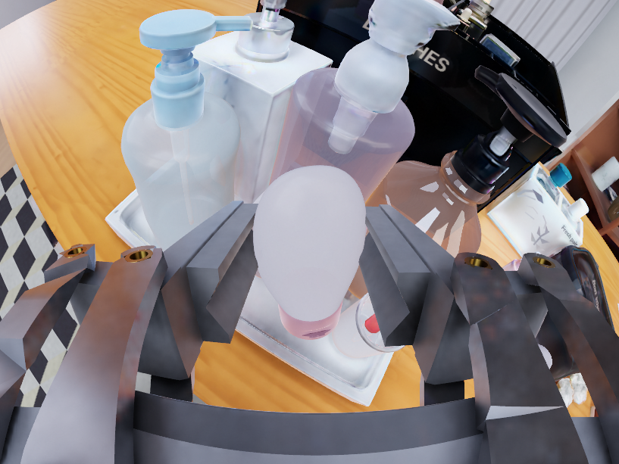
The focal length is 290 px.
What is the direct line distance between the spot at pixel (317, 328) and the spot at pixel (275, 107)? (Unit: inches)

4.6

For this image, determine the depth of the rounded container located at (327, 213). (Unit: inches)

3.4

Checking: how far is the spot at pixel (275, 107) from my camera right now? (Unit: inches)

5.8

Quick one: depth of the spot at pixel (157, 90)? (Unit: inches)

4.2

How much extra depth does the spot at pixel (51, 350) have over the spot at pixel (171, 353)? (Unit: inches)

23.8

